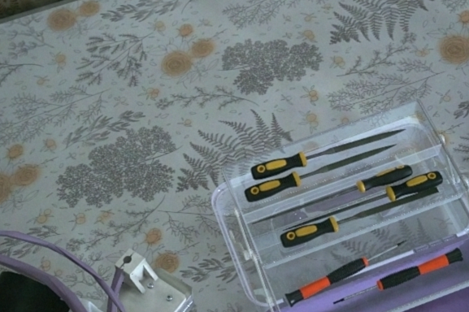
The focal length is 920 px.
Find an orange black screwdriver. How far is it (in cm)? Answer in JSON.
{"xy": [391, 278], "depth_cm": 95.6}
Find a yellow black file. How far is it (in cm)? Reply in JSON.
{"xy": [415, 188], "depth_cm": 96.5}
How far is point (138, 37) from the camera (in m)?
1.238
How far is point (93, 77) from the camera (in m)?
1.210
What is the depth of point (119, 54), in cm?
122.6
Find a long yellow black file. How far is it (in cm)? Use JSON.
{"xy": [286, 162], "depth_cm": 99.0}
